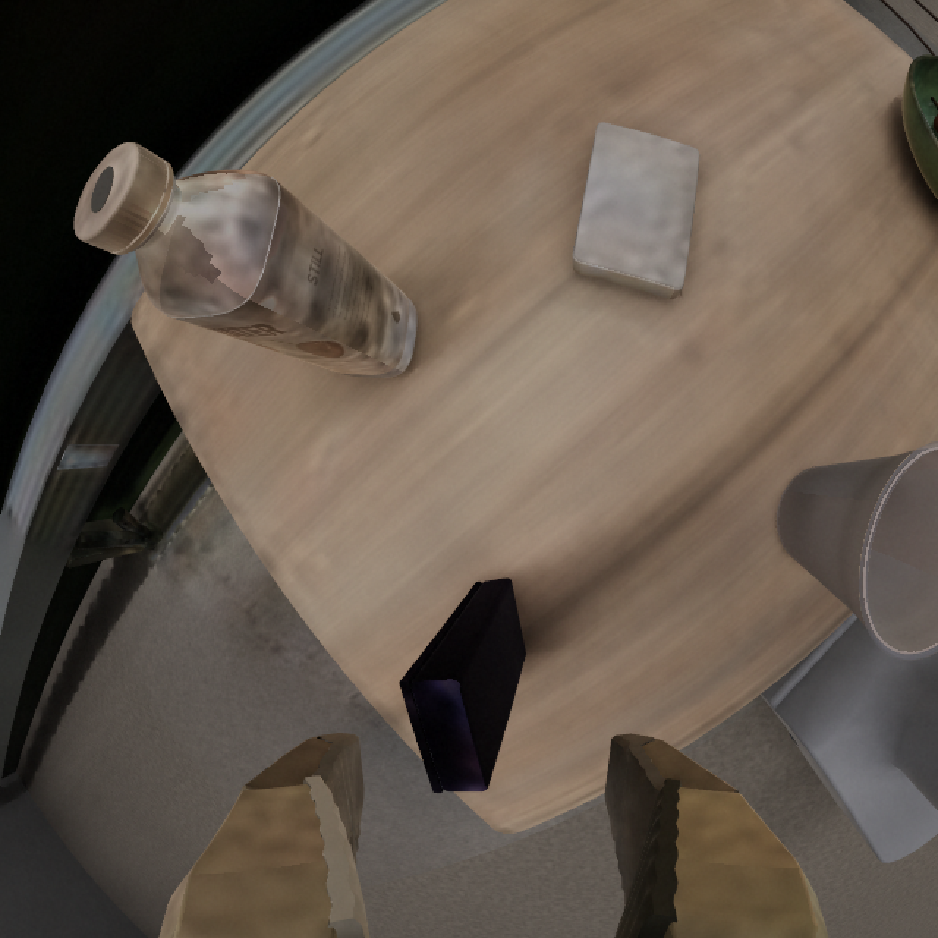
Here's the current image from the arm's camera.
find the forward offset of the white rectangular block from the fingertips along the gripper's axis Answer: The fingertips would draw level with the white rectangular block after a forward move of 10.4 cm.
Say whether the white rectangular block is left of the gripper. Answer: No
whats the distance to the black eraser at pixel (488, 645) from the gripper fingers Answer: The black eraser lies roughly 8.3 cm from the fingertips.
After going 8 cm forward, am I still short of the spot at pixel (370, 126)? Answer: Yes
Could you tell me how far to the left or right the spot at pixel (781, 415) is from the fingers? Answer: The left/right gap between the gripper fingers and the spot at pixel (781, 415) measures 19.1 cm right.
Distance of the spot at pixel (361, 584) from the lens? Answer: From the viewpoint of this photo, the spot at pixel (361, 584) is 31.1 cm away.
My fingers vs the spot at pixel (361, 584): how far apart, left to right? Answer: Lining my fingers up with the spot at pixel (361, 584) takes a sideways move of 8.0 cm left.
